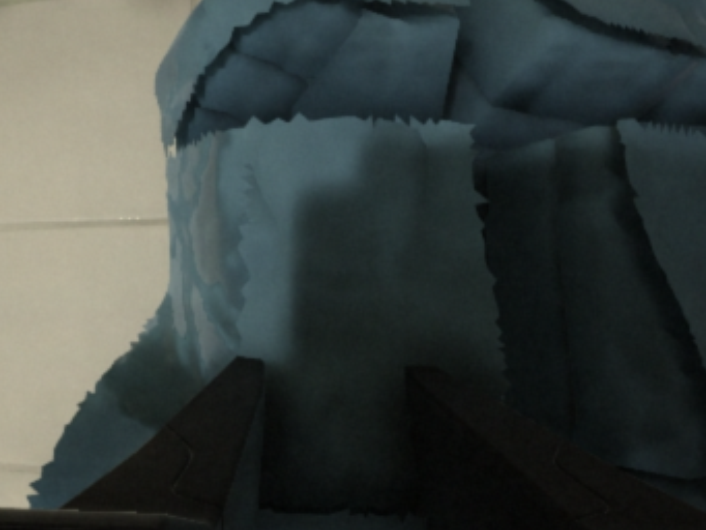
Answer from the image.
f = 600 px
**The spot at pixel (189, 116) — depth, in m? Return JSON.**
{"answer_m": 0.132}

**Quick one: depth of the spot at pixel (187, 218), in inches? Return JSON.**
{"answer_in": 4.9}

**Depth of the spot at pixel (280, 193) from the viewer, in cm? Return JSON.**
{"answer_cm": 10.6}

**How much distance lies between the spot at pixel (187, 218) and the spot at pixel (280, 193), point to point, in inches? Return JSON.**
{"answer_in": 1.1}

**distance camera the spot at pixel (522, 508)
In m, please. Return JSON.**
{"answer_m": 0.069}

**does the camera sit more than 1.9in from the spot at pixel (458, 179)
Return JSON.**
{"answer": true}

